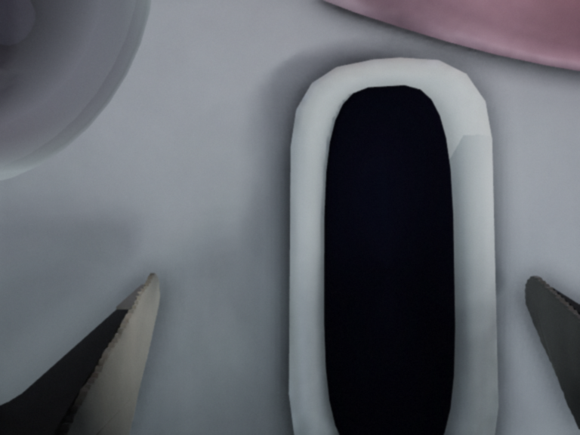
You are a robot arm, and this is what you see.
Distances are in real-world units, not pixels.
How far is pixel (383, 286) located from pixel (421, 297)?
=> 0.005 meters.
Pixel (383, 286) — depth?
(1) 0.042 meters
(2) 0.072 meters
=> (2) 0.072 meters
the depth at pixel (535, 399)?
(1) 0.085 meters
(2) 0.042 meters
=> (1) 0.085 meters
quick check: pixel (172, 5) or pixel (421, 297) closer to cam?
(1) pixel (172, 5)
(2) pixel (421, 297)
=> (2) pixel (421, 297)
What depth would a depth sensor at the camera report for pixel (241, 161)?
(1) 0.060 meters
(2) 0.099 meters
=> (2) 0.099 meters
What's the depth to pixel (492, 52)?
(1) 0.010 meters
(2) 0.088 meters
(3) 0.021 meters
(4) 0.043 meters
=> (2) 0.088 meters
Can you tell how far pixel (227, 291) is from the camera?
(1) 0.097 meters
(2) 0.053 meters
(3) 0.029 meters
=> (1) 0.097 meters
